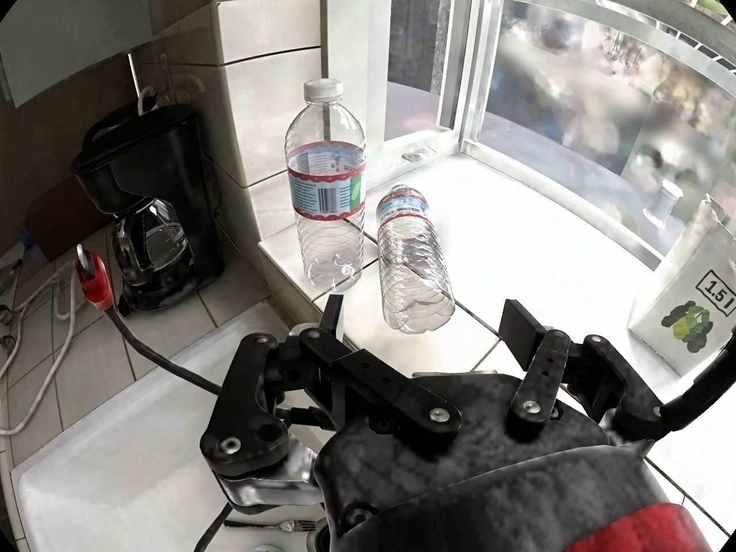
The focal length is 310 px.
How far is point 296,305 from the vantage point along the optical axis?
0.353 meters

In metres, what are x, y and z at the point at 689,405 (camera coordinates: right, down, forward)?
(0.091, 0.037, 0.047)

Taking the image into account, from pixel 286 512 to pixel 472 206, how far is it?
0.596 metres

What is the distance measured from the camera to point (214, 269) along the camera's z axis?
0.424 meters

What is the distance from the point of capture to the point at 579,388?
10.7cm

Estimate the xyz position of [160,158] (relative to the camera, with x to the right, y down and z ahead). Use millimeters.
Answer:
(-234, -132, 275)

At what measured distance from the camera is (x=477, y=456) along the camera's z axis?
6.2cm

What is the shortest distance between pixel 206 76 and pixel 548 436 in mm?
365

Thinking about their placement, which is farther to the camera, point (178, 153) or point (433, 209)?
point (433, 209)

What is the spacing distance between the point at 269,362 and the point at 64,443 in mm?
454

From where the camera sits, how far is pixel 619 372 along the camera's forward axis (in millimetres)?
82

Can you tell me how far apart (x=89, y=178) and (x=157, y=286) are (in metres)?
0.182

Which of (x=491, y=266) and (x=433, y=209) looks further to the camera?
(x=433, y=209)

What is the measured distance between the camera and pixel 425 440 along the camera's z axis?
0.064 m

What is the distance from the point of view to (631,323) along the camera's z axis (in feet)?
0.898

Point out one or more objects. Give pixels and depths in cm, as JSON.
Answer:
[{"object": "clear plastic bottle", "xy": [414, 276], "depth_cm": 24.5}, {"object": "cord", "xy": [32, 298], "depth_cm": 36.4}, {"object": "black coffee maker", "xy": [155, 137], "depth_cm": 25.4}, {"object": "wire shelf", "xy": [581, 6], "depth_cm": 20.1}]

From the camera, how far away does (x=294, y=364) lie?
0.339 ft

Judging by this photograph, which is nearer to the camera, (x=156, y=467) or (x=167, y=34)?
(x=167, y=34)
